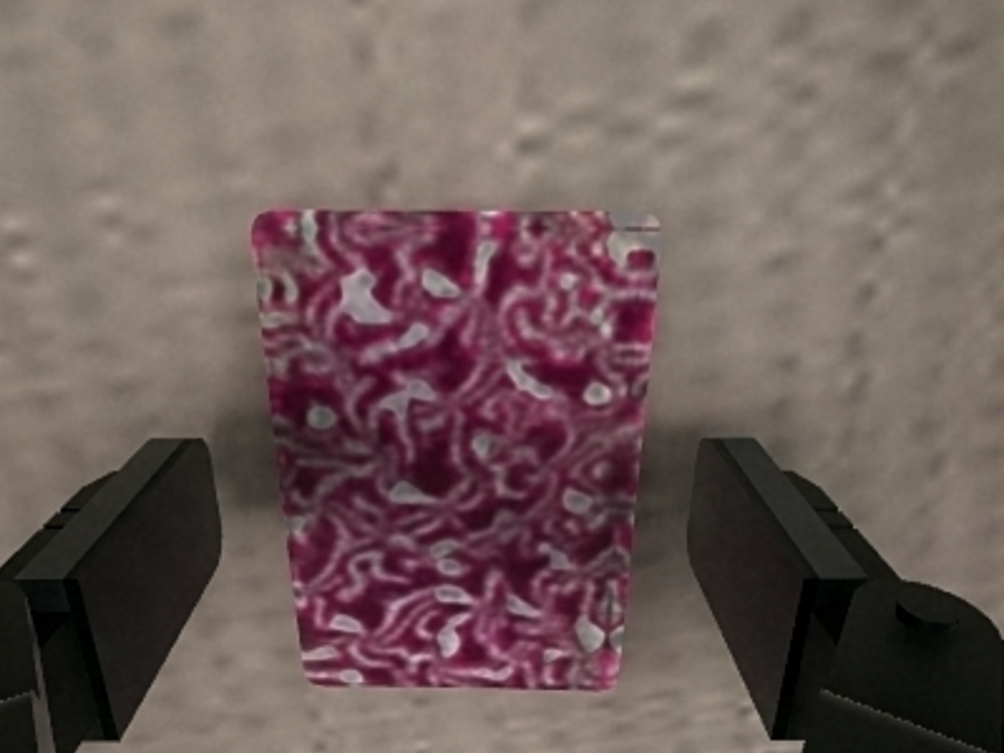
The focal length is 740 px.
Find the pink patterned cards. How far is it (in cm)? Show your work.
Position in the image: (524, 353)
Edge pixels: (274, 447), (641, 452)
Span in the image = √((641 - 274)² + (452 - 447)²) = 367 px
True span ≈ 5.8 cm
Depth = focal length · true span / span in the image = 740 · 5.8 / 367 = 11.7 cm
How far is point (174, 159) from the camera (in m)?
0.102
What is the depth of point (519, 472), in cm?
12.0
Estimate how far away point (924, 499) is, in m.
0.125
